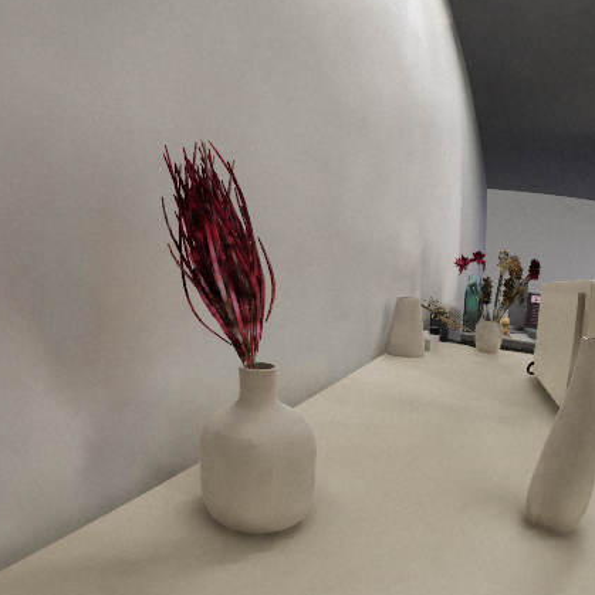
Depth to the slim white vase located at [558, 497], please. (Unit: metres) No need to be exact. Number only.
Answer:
0.19
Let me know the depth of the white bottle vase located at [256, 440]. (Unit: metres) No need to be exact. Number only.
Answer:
0.20
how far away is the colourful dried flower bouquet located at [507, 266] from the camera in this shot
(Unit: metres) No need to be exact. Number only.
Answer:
0.80
